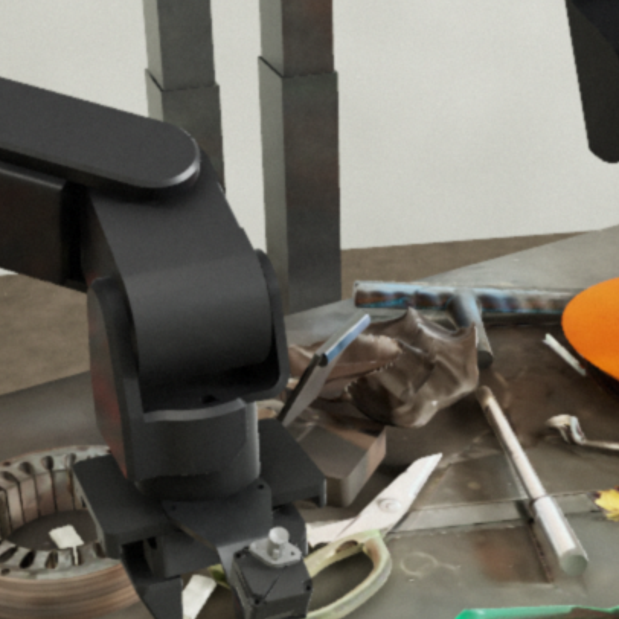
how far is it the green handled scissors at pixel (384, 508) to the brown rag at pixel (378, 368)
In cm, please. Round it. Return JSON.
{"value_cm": 13}
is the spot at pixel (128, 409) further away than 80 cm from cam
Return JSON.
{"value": false}
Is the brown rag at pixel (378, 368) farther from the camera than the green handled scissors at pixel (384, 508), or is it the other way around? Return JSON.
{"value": "brown rag"}
